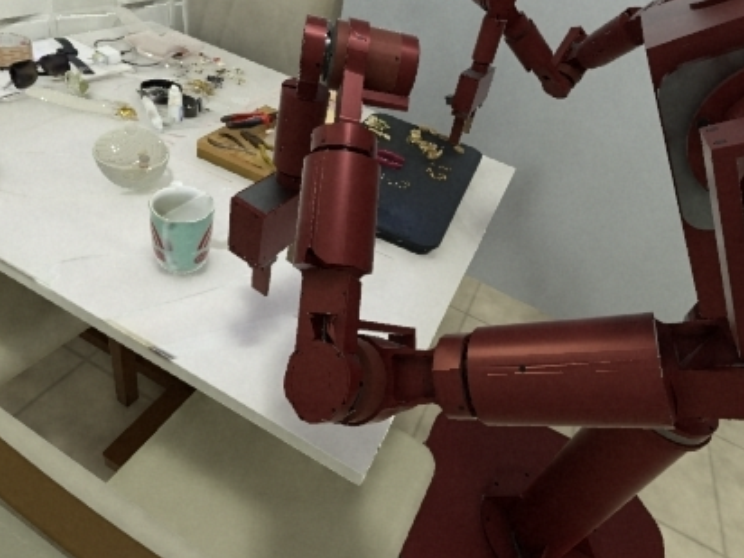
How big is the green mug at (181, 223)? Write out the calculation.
Real span ≈ 12.6 cm
Edges: (181, 182), (181, 272)
Span in the image = 272 − 182 = 90 px
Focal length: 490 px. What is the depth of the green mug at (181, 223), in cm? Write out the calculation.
Depth = focal length × real span ÷ span in the image = 490 × 12.6 ÷ 90 = 68.6 cm
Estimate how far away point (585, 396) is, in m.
0.31
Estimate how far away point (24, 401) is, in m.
1.25
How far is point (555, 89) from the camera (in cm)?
115.2
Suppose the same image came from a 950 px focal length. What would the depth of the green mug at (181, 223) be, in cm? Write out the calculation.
Depth = focal length × real span ÷ span in the image = 950 × 12.6 ÷ 90 = 133.0 cm
